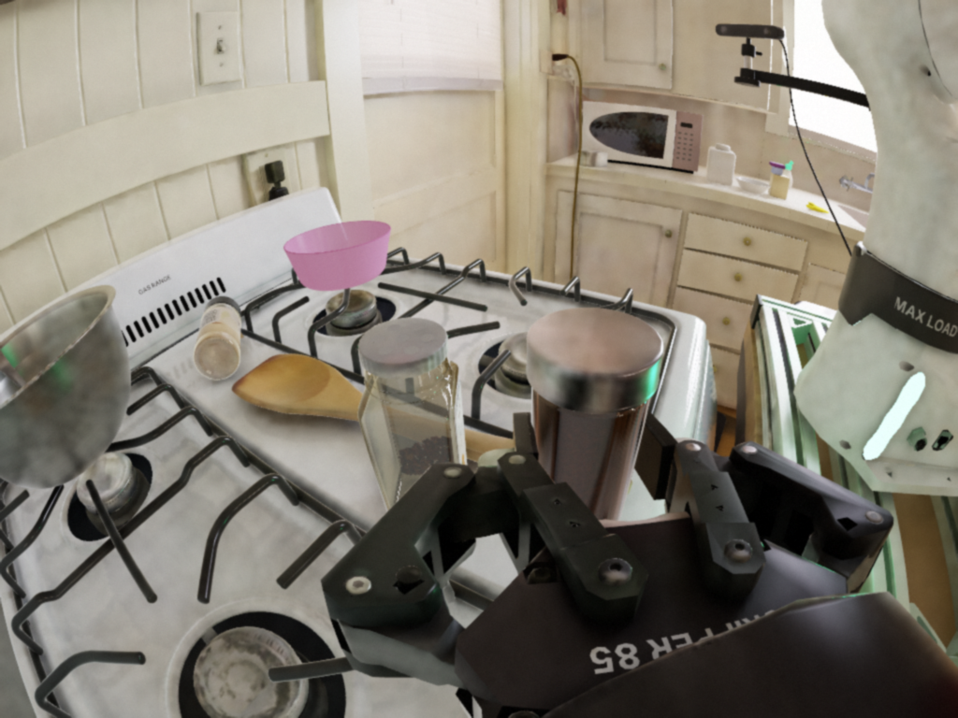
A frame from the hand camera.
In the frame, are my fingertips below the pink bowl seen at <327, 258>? Yes.
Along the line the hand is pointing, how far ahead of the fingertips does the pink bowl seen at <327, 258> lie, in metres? About 0.233 metres along the axis.
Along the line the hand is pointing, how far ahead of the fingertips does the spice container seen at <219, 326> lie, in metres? About 0.168 metres along the axis.
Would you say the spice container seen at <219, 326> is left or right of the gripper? The spice container seen at <219, 326>? left.
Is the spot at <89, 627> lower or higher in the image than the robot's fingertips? The spot at <89, 627> is lower in the image.
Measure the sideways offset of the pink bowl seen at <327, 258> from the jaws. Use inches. Estimate: 7.6 inches left.
